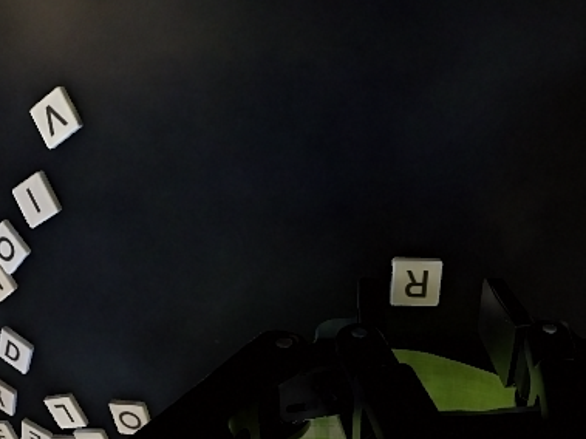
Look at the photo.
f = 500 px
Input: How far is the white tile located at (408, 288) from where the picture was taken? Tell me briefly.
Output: Around 7.2 inches.
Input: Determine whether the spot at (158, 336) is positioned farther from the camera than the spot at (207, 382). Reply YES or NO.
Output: YES
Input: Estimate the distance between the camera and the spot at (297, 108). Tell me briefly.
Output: Roughly 6.8 inches.
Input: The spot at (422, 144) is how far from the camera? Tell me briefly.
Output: Close to 6.8 inches.
